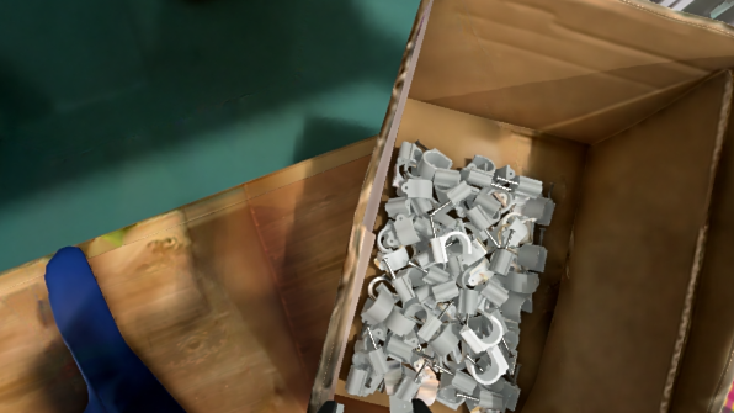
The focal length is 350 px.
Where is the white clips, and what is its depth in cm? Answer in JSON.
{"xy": [509, 261], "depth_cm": 22.7}
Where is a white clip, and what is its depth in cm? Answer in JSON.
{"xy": [474, 342], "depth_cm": 21.1}
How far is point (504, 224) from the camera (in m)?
0.236
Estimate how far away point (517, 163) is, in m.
0.256
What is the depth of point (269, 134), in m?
0.371
